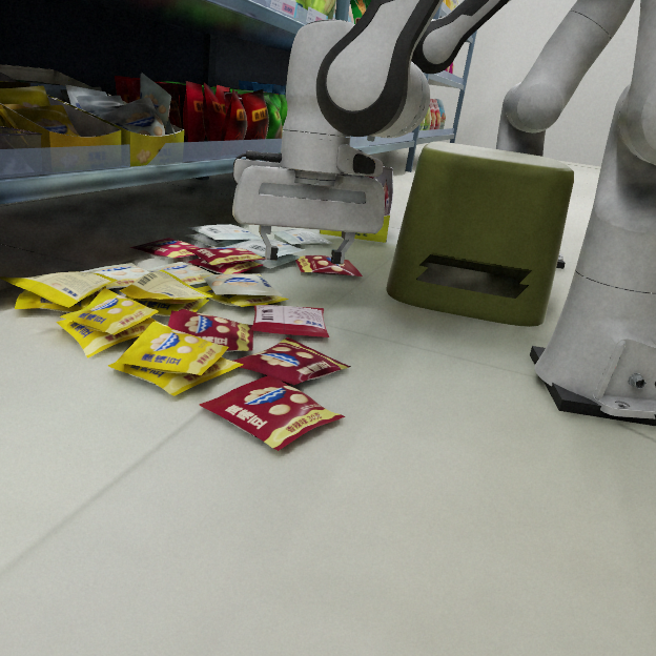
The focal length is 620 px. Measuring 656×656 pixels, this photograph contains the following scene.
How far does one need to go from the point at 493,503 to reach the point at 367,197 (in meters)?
0.436

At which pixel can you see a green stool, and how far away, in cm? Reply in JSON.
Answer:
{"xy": [528, 203], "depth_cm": 95.7}

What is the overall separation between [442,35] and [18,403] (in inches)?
42.02

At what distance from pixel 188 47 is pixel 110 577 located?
1.692 metres

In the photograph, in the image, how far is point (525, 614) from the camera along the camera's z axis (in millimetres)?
429

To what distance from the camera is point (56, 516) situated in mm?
460

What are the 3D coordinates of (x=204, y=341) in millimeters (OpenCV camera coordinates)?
(-145, 15, 721)

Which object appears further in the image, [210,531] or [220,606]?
[210,531]

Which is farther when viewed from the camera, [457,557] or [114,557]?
[457,557]

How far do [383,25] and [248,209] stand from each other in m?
0.274

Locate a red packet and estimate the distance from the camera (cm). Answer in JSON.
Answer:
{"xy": [266, 320], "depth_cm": 85.4}

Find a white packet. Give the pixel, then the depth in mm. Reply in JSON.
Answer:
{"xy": [224, 232], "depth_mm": 1224}

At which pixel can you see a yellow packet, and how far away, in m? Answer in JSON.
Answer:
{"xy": [146, 287], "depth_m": 0.874}

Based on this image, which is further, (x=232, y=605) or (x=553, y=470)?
(x=553, y=470)

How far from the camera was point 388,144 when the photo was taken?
2.478m

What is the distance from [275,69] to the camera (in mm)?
2327

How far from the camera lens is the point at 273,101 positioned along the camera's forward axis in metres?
1.564

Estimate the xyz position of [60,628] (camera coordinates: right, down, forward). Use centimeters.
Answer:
(-16.1, 18.1, 37.1)

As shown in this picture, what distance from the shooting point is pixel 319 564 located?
0.449 metres

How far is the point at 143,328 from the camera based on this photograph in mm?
778

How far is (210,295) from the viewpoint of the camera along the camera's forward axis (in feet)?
2.934
